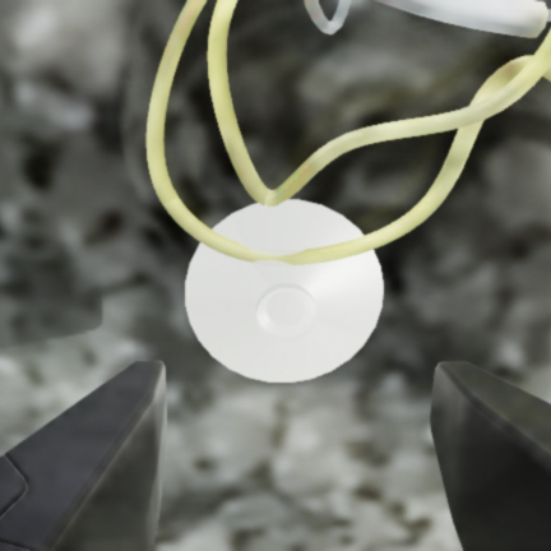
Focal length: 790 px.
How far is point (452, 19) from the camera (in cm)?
9.7
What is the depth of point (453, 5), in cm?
9.5
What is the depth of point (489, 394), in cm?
9.2
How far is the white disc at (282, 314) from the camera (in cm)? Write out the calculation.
Real size ~ 3.1 cm
Edges: (186, 310), (377, 318)
Apparent size = sqrt((377 - 186)**2 + (318 - 310)**2) = 191 px
Distance from the camera = focal length * real size / apparent size = 790 * 3.1 / 191 = 12.8 cm
